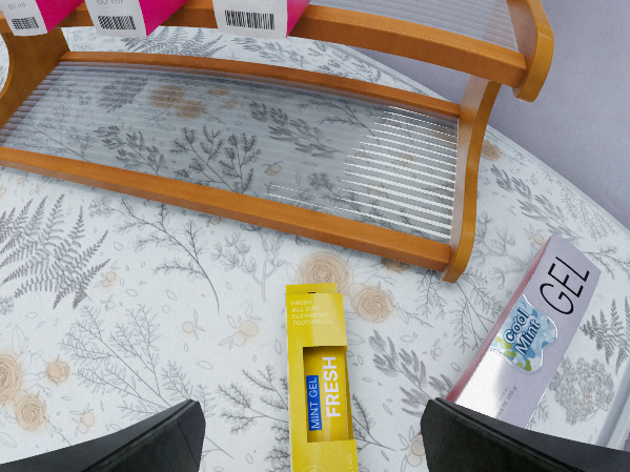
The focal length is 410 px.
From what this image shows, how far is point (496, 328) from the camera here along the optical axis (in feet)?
0.806

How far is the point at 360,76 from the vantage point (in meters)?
0.420

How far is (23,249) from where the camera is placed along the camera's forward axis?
0.297 m

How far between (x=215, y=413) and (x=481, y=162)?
30.9 centimetres

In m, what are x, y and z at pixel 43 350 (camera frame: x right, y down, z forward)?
(-0.203, 0.084, 0.253)

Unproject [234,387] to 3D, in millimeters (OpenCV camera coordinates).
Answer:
(-52, 98, 250)

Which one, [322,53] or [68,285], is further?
[322,53]

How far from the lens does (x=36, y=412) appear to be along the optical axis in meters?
0.228

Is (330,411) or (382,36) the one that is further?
(330,411)

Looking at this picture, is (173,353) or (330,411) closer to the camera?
(330,411)

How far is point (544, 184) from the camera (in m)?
0.352

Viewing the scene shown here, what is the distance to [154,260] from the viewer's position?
29.6 centimetres

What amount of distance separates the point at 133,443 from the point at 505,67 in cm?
21.8

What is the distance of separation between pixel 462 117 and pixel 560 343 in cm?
21.5

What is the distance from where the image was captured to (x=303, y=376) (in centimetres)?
22.2

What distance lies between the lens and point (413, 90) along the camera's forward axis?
1.348ft

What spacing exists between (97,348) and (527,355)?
0.290 m
